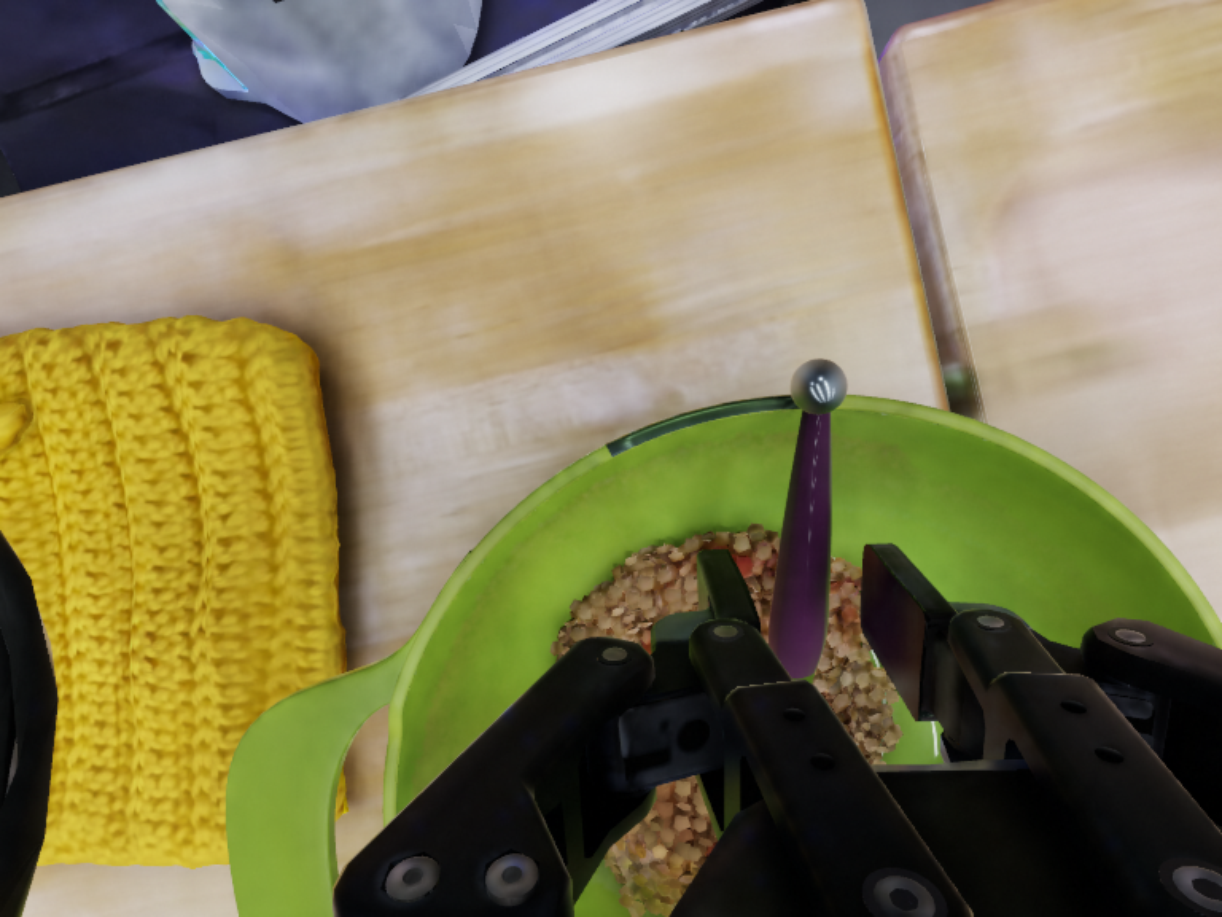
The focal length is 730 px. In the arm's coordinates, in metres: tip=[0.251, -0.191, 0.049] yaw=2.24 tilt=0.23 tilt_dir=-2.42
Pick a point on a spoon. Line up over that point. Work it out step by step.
Spoon: pixel (793, 597)
Spot straight below the gripper: (790, 580)
Offset right in the picture ≈ 0.000 m
Offset up in the picture ≈ -0.004 m
Picture right, in the arm's axes = (cos(yaw), sin(yaw)) = (cos(2.24), sin(2.24)) = (-0.620, 0.784)
Picture up, in the arm's axes = (-sin(yaw), cos(yaw)) = (-0.784, -0.620)
Move = offset right * picture right + offset up * picture up = 0.000 * (-0.620, 0.784) + (-0.004) * (-0.784, -0.620) = (0.003, 0.002) m
New position = tip + move = (0.251, -0.191) + (0.003, 0.002) = (0.254, -0.189) m
Distance to move = sqrt(0.003^2 + 0.002^2) = 0.004 m
Already lined up (within 0.02 m)? 0.004 < 0.02, so yes
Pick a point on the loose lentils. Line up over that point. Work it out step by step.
Loose lentils: pixel (610, 621)
Spot straight below the gripper: (790, 580)
Offset right in the picture ≈ -0.045 m
Offset up in the picture ≈ -0.020 m
Picture right, in the arm's axes = (cos(yaw), sin(yaw)) = (cos(2.24), sin(2.24)) = (-0.620, 0.784)
Picture up, in the arm's axes = (-sin(yaw), cos(yaw)) = (-0.784, -0.620)
Move = offset right * picture right + offset up * picture up = -0.045 * (-0.620, 0.784) + (-0.020) * (-0.784, -0.620) = (0.044, -0.023) m
New position = tip + move = (0.251, -0.191) + (0.044, -0.023) = (0.295, -0.214) m
Distance to move = sqrt(0.044^2 + (-0.023)^2) = 0.050 m
Already lined up (within 0.02 m)? 0.050 >= 0.02, so no
